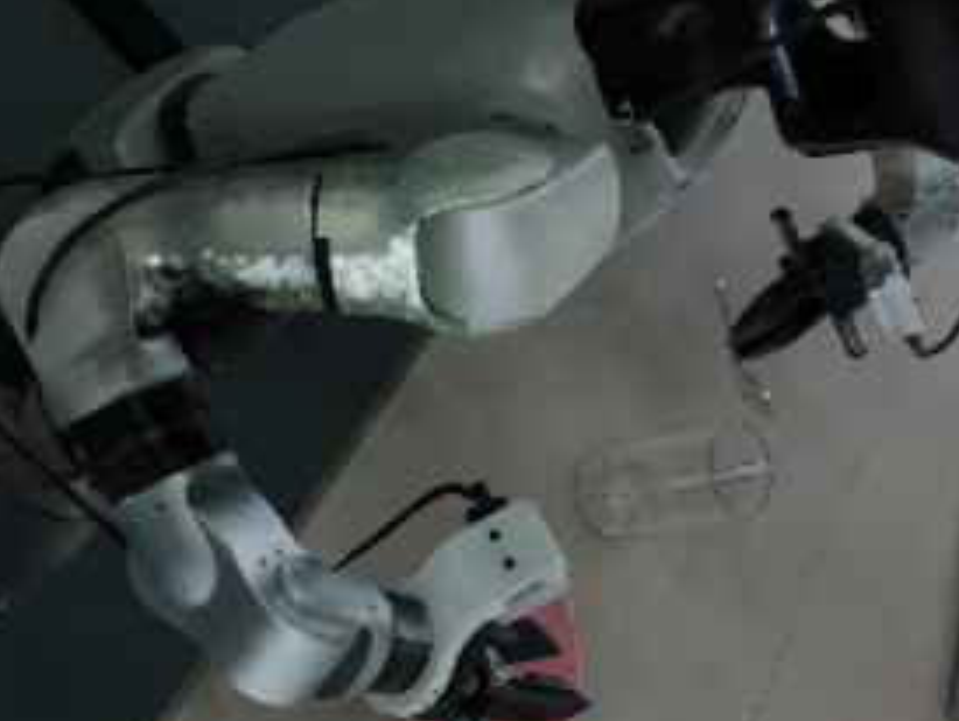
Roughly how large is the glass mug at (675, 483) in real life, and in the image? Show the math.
Real size ≈ 13.5 cm
Opposite edges: (584, 504), (769, 462)
Size in pixels = √((769 − 584)² + (504 − 462)²) = 190 px
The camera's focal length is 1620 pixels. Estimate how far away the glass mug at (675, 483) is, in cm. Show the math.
Distance from the camera = focal length × real size / size in pixels = 1620 × 13.5 / 190 = 115.1 cm
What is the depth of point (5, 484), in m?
1.065
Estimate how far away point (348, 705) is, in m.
0.973
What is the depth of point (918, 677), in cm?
141.4
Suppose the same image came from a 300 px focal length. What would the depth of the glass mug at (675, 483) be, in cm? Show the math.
Distance from the camera = focal length × real size / size in pixels = 300 × 13.5 / 190 = 21.3 cm
